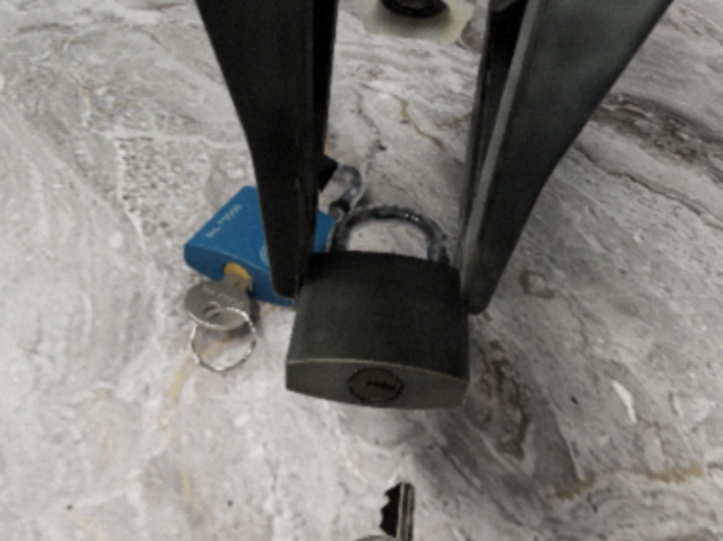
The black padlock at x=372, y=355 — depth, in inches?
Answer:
About 4.7 in from the camera.
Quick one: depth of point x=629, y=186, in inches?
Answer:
Point x=629, y=186 sits about 11.2 in away.
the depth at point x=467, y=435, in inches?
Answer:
7.5 in from the camera.
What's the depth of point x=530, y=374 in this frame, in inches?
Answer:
Its depth is about 8.2 in.
